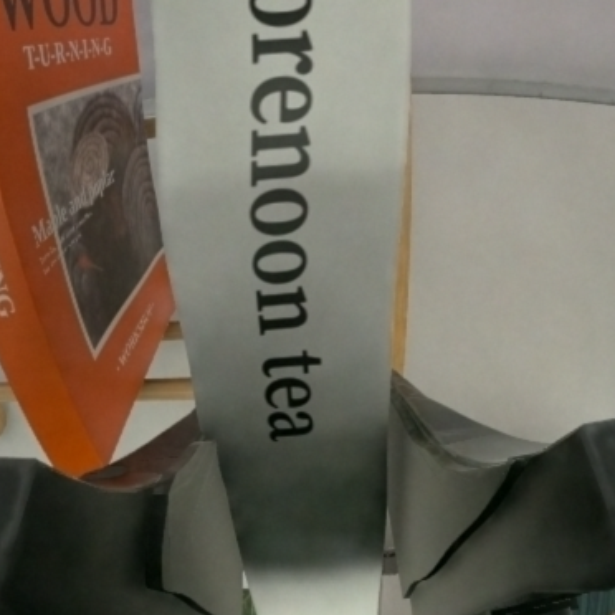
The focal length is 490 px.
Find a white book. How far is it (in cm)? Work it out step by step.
Position in the image: (293, 230)
Edges: (160, 221), (401, 210)
Size in pixels = √((401 - 160)² + (221 - 210)²) = 241 px
True size ≈ 3.8 cm
Distance = focal length × true size / size in pixels = 490 × 3.8 / 241 = 7.7 cm
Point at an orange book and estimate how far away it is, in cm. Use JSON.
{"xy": [60, 108], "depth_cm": 20.0}
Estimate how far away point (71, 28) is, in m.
0.20
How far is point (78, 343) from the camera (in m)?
0.23
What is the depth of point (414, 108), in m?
0.44
